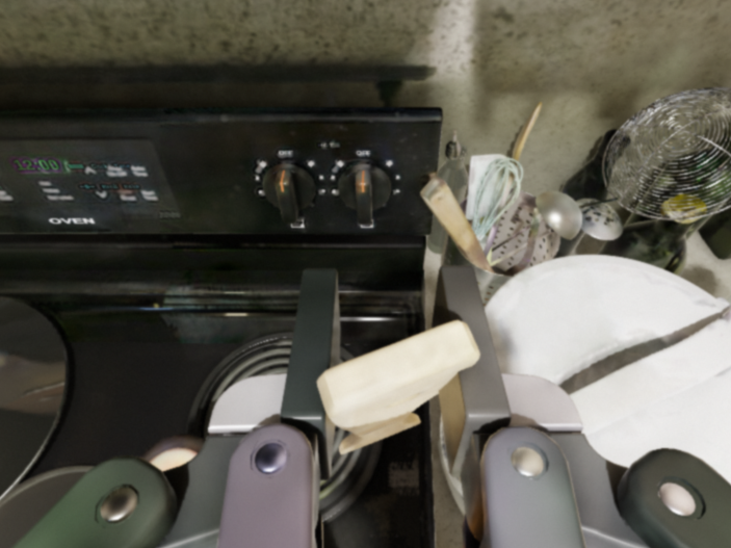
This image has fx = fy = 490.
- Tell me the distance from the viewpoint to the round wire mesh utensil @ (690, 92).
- about 46.6 centimetres
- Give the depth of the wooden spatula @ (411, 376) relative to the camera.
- about 7.3 centimetres
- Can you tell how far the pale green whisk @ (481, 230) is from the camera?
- about 57.5 centimetres
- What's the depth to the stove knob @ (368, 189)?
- about 43.9 centimetres
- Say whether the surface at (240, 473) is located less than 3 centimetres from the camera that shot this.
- no
